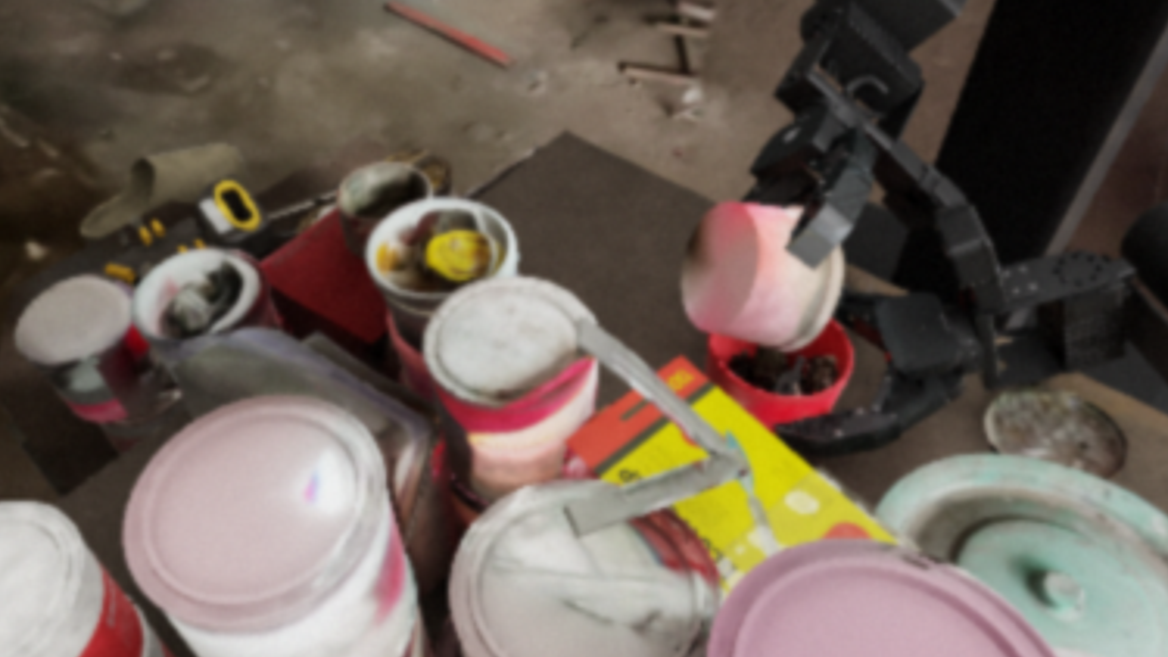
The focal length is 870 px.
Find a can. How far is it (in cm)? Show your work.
Position in the image: (278, 552)
Edges: (180, 633), (385, 477)
Apparent size = √((385 − 180)² + (633 − 477)²) = 258 px
True size ≈ 10.0 cm
Distance = focal length × true size ÷ apparent size = 870 × 10.0 ÷ 258 = 33.7 cm
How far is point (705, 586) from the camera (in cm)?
37.7
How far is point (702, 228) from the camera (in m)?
0.66
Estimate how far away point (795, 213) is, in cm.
62.3
